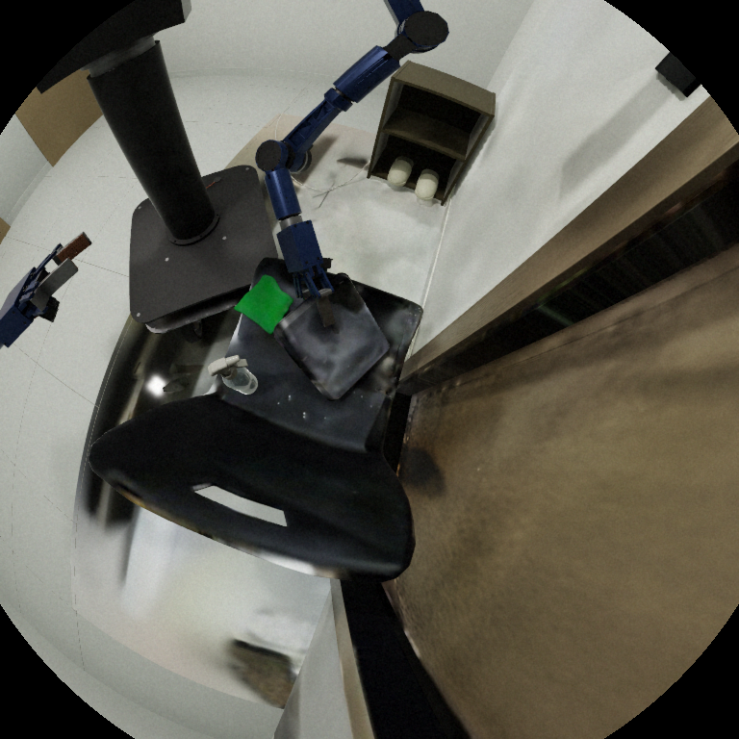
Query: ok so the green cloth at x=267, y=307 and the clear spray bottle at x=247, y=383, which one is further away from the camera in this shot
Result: the green cloth
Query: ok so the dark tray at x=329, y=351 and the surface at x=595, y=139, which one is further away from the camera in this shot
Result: the dark tray at x=329, y=351
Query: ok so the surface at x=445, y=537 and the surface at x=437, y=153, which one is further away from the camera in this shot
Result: the surface at x=437, y=153
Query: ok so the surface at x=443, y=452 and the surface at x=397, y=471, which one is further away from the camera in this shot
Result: the surface at x=397, y=471
